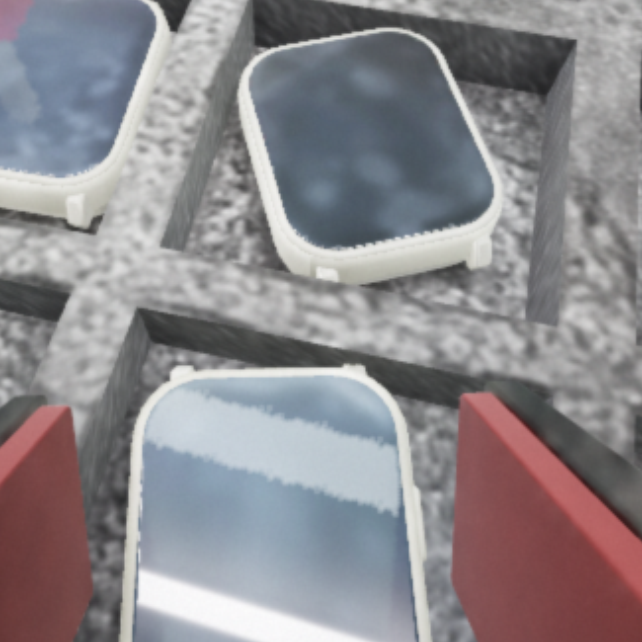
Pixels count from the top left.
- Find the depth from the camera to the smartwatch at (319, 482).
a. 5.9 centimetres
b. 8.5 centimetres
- b
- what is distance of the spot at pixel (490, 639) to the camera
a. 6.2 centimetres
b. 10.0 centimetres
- a
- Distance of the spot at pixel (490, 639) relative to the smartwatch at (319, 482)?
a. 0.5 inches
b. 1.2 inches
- b
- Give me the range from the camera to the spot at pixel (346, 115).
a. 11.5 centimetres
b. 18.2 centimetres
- a
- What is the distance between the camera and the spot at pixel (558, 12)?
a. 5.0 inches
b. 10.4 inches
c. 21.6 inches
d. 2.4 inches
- a
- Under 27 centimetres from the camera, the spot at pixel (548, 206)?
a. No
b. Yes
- b
